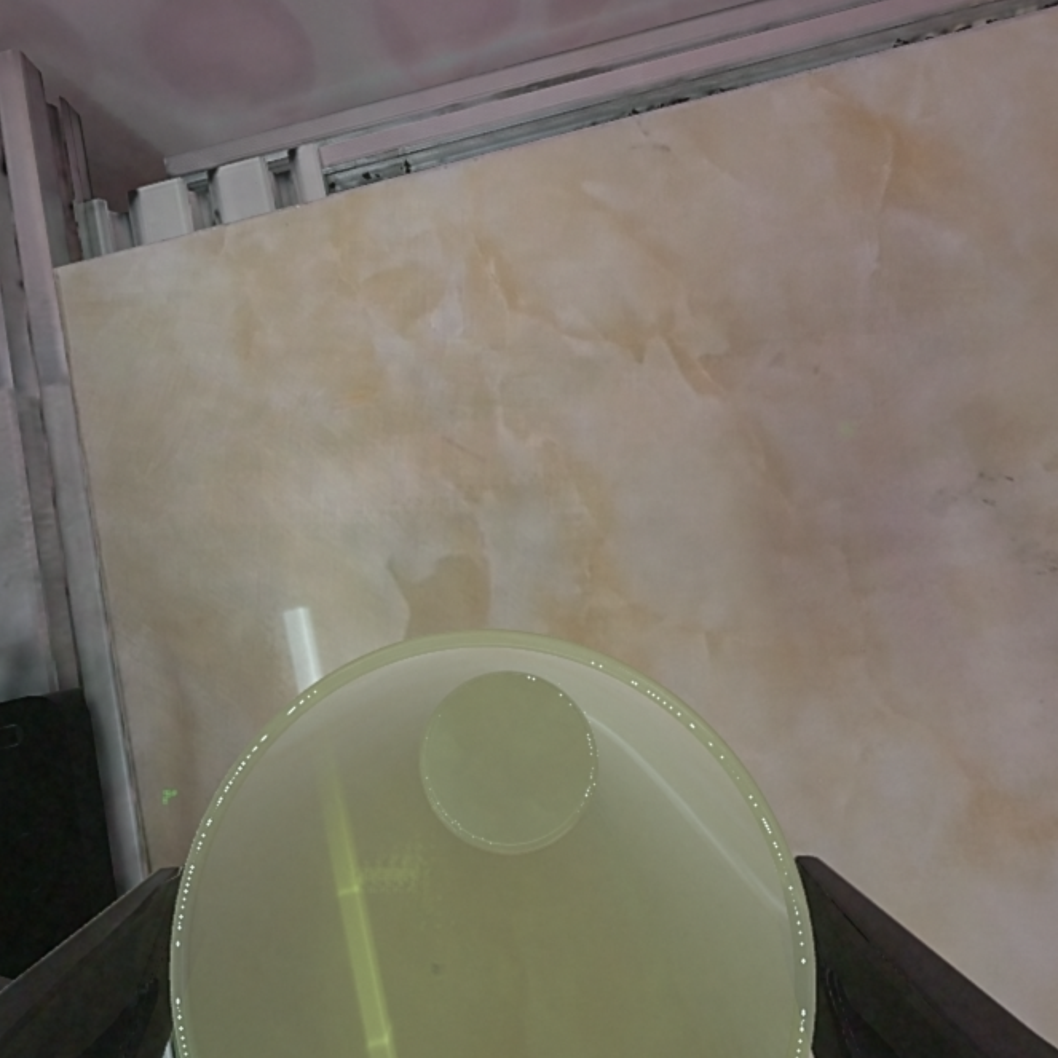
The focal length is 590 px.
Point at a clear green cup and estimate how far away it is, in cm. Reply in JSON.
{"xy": [521, 838], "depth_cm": 16.2}
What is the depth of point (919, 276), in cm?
18.0
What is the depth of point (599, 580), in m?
0.174
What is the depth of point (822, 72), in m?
0.189
